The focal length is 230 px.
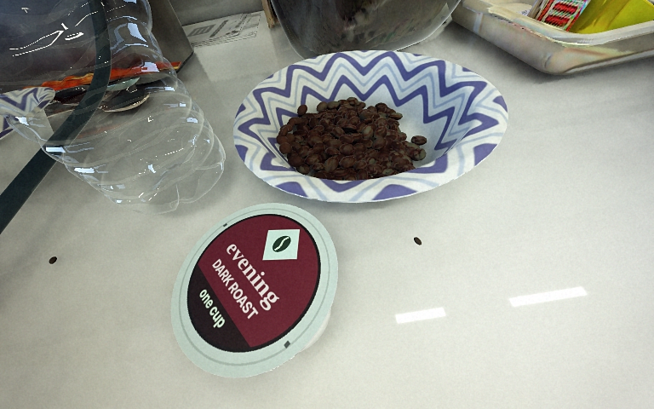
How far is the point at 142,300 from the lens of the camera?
0.366 ft

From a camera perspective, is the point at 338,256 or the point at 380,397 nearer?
the point at 380,397

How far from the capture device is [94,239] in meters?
0.139

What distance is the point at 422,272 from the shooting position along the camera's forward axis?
0.337 ft

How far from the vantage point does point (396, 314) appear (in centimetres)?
9.4

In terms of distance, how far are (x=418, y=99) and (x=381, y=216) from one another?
96mm

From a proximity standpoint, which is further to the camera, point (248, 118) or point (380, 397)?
point (248, 118)

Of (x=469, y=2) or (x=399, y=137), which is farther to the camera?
(x=469, y=2)

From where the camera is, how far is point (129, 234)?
0.138m

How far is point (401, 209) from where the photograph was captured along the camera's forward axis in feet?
0.408

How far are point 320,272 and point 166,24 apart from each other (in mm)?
372

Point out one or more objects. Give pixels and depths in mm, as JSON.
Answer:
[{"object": "coffee pod", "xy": [269, 309], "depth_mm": 58}]

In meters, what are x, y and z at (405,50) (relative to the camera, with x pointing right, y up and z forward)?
(0.085, 0.166, 0.245)

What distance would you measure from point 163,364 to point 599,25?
0.345 metres

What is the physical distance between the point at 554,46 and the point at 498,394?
0.229m

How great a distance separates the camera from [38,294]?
12.1 cm

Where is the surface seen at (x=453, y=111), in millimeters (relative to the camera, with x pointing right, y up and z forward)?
(74, 55, 133)

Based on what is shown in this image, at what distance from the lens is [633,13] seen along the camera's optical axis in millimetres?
157
